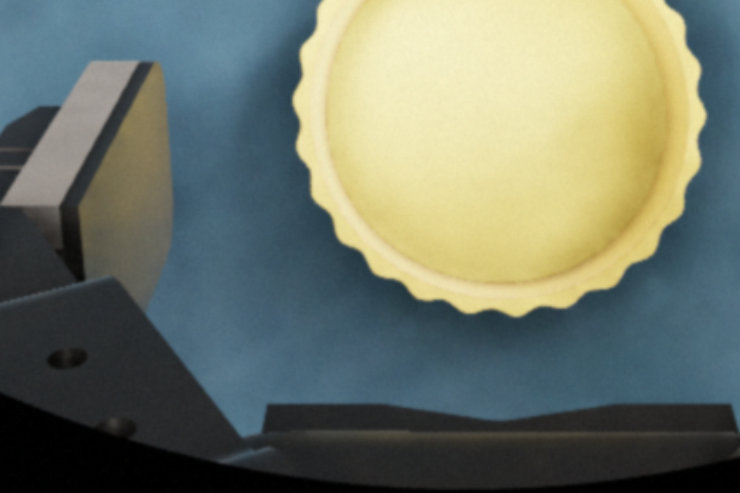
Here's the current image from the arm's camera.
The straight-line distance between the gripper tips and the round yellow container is 2.3 cm.
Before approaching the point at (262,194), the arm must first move 2.7 cm to the left and 1.5 cm down.
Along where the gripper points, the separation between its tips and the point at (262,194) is 2.0 cm.
